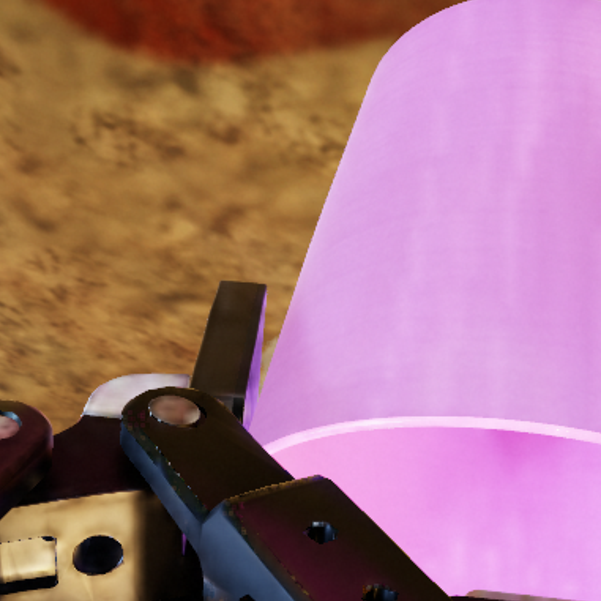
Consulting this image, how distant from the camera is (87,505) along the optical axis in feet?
0.366

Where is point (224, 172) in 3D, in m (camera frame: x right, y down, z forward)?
(-0.021, -0.035, 0.292)

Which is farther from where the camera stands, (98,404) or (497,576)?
(497,576)

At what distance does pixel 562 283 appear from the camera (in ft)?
0.418

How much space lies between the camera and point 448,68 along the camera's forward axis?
0.157m

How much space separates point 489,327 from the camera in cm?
12.4

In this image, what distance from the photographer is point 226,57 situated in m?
0.255

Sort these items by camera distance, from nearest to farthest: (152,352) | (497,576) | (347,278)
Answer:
(347,278) → (497,576) → (152,352)

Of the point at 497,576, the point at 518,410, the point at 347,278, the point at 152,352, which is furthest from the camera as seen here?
the point at 152,352

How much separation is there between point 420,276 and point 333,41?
12.7 centimetres

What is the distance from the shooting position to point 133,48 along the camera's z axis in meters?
0.257

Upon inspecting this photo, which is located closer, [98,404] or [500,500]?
[98,404]

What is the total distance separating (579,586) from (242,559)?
10.1 cm

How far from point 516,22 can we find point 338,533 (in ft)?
0.311

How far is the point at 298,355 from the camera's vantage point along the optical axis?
5.51 inches

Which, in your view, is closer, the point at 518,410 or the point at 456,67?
the point at 518,410

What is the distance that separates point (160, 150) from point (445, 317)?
176 mm

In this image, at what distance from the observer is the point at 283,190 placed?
11.61 inches

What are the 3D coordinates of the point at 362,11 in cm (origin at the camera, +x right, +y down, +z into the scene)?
(1.4, -6.4, 23.7)

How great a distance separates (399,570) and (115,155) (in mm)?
222

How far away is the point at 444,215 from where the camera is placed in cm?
13.7

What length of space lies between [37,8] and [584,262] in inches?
6.60

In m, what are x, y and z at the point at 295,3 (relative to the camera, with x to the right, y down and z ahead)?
(-0.001, -0.066, 0.238)
